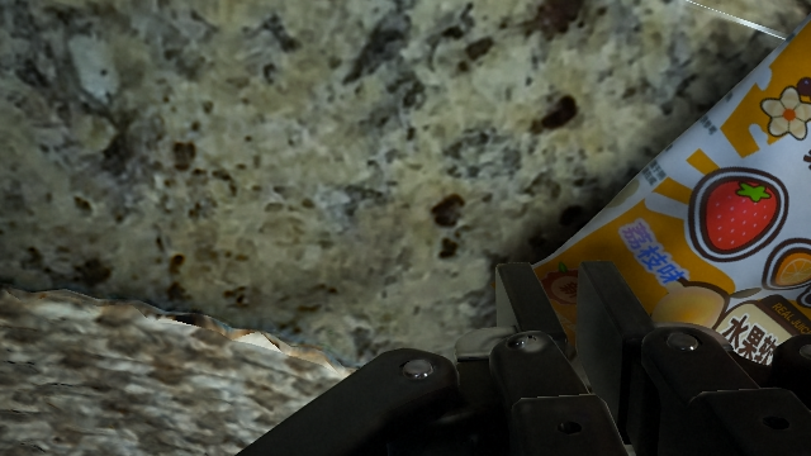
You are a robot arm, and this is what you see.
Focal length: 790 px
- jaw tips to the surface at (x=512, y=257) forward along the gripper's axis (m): 0.033
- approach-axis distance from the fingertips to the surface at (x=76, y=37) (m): 0.013
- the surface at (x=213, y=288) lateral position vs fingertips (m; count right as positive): -0.081
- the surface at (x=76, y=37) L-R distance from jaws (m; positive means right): -0.100
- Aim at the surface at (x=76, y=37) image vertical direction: up
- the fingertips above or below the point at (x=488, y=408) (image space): above
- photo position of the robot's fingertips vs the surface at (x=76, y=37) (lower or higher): lower
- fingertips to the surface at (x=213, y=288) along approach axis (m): 0.035
